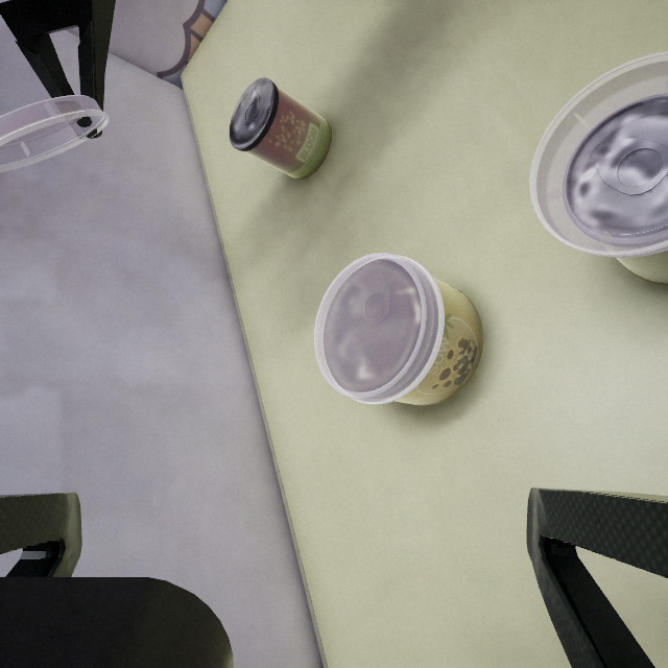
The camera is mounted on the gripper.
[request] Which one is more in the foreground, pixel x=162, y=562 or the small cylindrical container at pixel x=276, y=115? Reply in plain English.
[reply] Pixel x=162, y=562 is in front.
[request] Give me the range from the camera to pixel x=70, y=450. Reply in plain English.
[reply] About 11.7 inches.
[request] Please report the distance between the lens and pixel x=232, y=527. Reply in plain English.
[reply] Approximately 13.3 inches.
